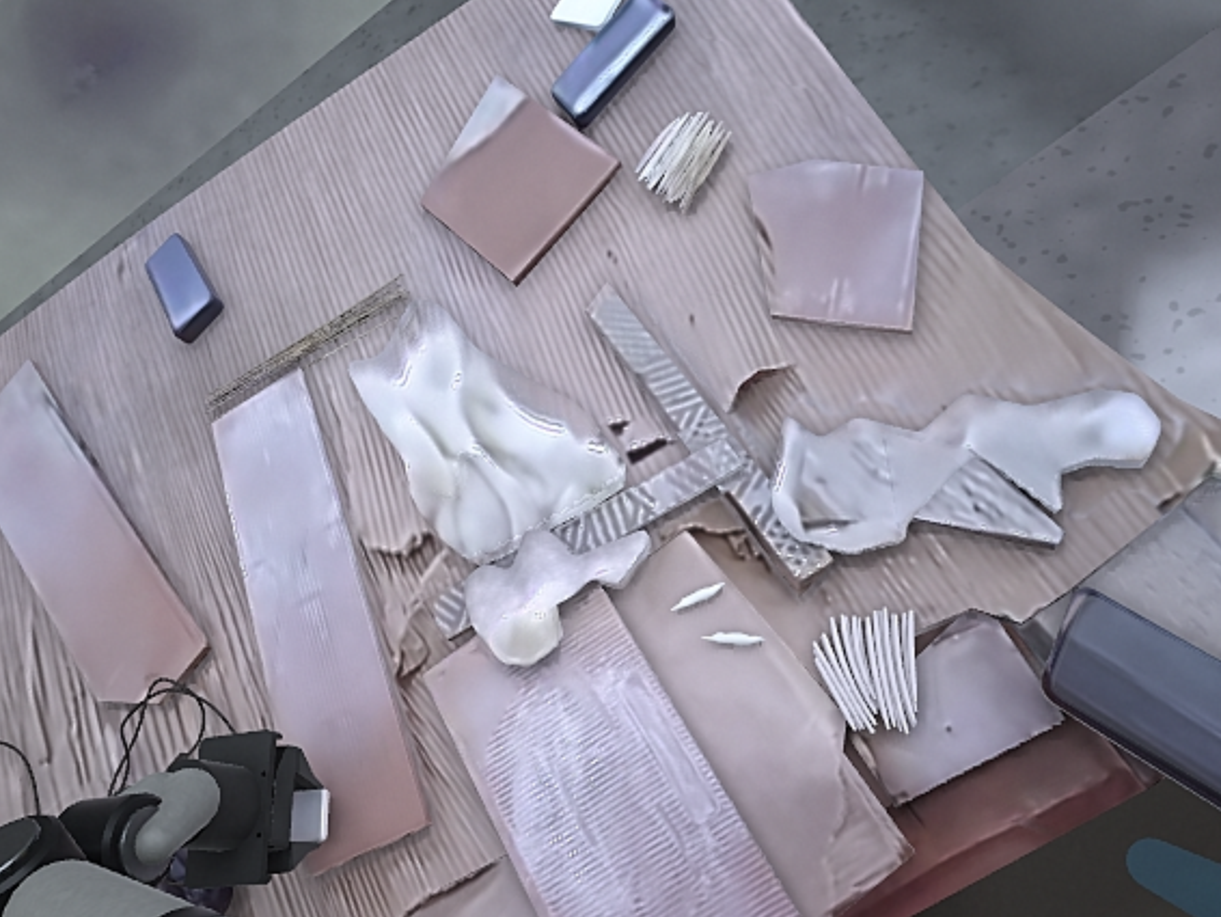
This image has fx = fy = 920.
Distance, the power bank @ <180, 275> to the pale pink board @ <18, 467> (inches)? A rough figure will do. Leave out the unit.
11
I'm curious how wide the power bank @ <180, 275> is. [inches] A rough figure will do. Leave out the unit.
2
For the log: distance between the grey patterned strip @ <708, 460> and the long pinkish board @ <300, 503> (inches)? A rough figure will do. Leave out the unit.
15
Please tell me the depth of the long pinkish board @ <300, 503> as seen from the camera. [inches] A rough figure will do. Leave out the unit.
34
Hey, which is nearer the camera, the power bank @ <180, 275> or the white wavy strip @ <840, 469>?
white wavy strip
